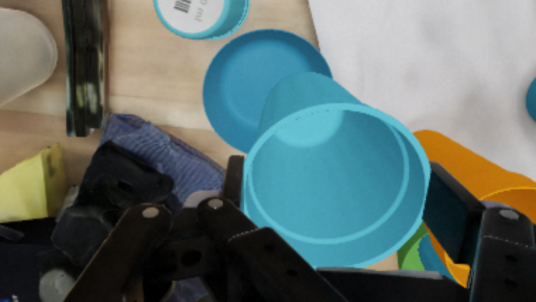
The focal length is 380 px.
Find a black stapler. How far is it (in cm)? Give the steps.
Location: (85, 88)
Edges: (66, 56), (109, 54)
Apparent size = √((109 - 66)² + (56 - 54)²) = 43 px
Physical size ≈ 4.0 cm
Depth = focal length × physical size / apparent size = 380 × 4.0 / 43 = 35.3 cm
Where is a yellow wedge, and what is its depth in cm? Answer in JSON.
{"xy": [40, 198], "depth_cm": 39.0}
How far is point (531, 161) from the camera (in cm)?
36.9
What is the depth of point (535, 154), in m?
0.370
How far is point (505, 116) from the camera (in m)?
0.358
